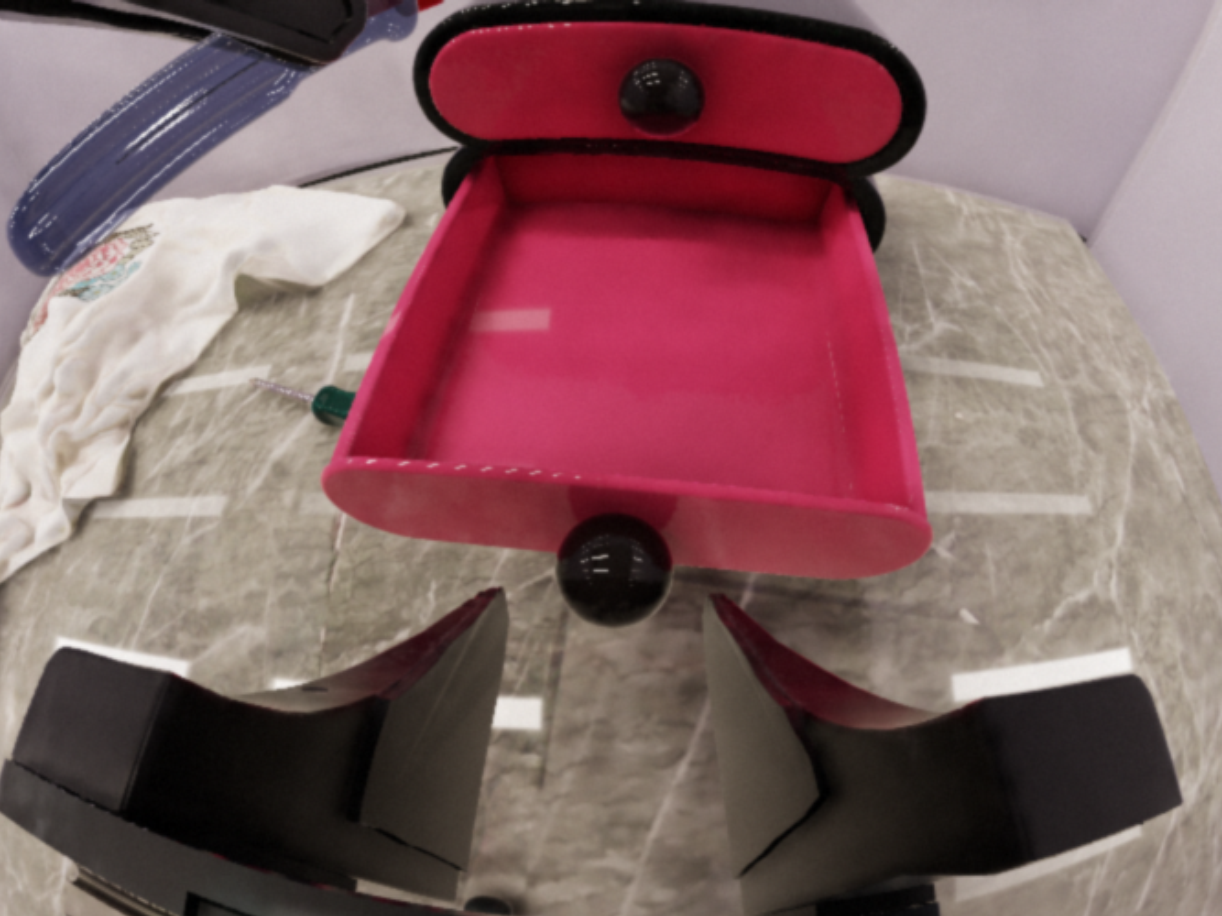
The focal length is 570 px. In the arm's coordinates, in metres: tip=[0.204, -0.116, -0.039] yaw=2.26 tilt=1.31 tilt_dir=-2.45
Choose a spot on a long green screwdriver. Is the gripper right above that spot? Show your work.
Long green screwdriver: at (330, 407)
Going straight down, the gripper lands at: (607, 615)
Error right in the image ≈ -0.150 m
Error up in the image ≈ 0.121 m
Image right, in the arm's axes = (cos(yaw), sin(yaw)) = (cos(2.26), sin(2.26)) = (-0.636, 0.772)
Image up, in the arm's axes = (-sin(yaw), cos(yaw)) = (-0.772, -0.636)
Move = error right × image right + error up × image up = -0.150 × (-0.636, 0.772) + 0.121 × (-0.772, -0.636) = (0.002, -0.193) m
Goal = tip + move = (0.204, -0.116) + (0.002, -0.193) = (0.206, -0.309) m
Length of the move = √(0.002² + (-0.193)²) = 0.193 m
Lined up (within 0.02 m)? 0.193 ≥ 0.02, so no
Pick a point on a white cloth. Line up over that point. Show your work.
White cloth: at (105, 350)
Going straight down, the gripper lands at: (607, 615)
Error right in the image ≈ -0.351 m
Error up in the image ≈ 0.166 m
Image right, in the arm's axes = (cos(yaw), sin(yaw)) = (cos(2.26), sin(2.26)) = (-0.636, 0.772)
Image up, in the arm's axes = (-sin(yaw), cos(yaw)) = (-0.772, -0.636)
Move = error right × image right + error up × image up = -0.351 × (-0.636, 0.772) + 0.166 × (-0.772, -0.636) = (0.095, -0.377) m
Goal = tip + move = (0.204, -0.116) + (0.095, -0.377) = (0.299, -0.493) m
Length of the move = √(0.095² + (-0.377)²) = 0.389 m
Lined up already (within 0.02 m)? 0.389 ≥ 0.02, so no
